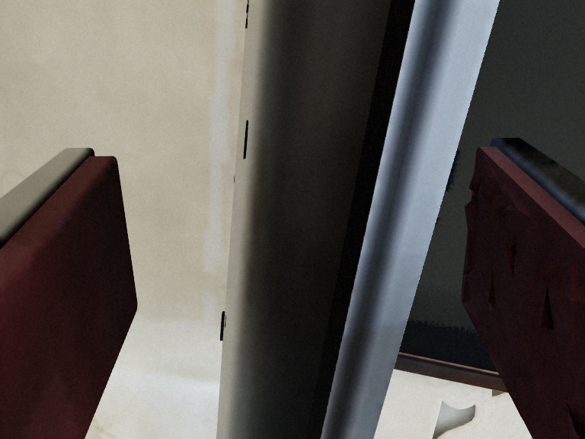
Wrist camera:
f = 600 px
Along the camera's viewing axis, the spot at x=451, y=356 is 34 centimetres out.
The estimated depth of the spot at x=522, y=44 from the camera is 25 centimetres.
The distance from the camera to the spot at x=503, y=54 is 25 centimetres.
